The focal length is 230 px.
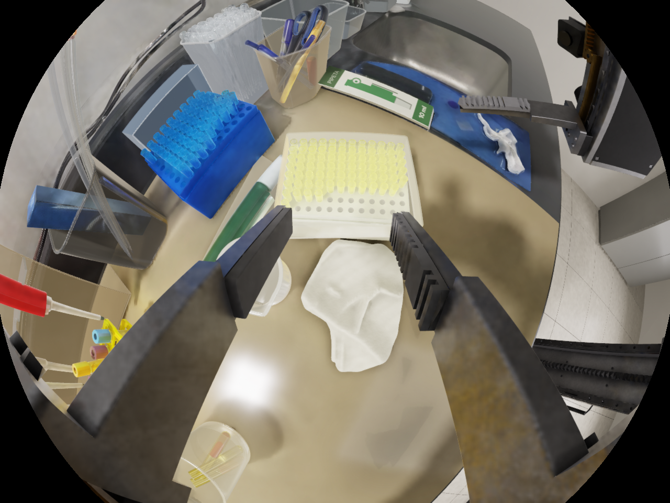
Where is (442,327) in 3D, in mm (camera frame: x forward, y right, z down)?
(46, 24, 17)

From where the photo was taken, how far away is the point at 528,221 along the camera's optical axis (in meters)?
0.252

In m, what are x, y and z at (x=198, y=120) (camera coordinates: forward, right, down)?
(0.196, -0.147, -0.141)

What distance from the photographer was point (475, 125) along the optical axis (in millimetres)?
285

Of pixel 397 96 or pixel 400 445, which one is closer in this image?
pixel 400 445

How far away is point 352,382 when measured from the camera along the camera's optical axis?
0.216m

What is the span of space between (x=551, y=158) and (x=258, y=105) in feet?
1.711

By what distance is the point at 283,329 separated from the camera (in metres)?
0.229

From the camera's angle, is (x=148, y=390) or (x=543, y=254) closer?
(x=148, y=390)

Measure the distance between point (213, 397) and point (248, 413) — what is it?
4.6cm

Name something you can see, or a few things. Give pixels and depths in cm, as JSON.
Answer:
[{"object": "white tissue", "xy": [356, 324], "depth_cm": 21.3}, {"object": "clear pipette", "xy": [81, 170], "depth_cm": 10.4}, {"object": "red pipette", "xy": [89, 314], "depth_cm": 16.0}, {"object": "translucent plastic container", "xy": [301, 70], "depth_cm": 23.1}, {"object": "blue tip box", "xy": [210, 131], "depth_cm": 19.7}]

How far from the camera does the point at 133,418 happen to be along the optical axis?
0.054ft

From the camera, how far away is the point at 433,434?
198mm

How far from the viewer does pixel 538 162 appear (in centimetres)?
27.6

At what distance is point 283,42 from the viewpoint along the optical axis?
23.4 centimetres

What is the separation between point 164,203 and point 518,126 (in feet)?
1.943

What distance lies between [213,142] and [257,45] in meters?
0.142

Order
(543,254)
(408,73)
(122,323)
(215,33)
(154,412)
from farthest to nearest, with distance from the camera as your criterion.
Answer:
(408,73) > (543,254) > (122,323) > (215,33) > (154,412)
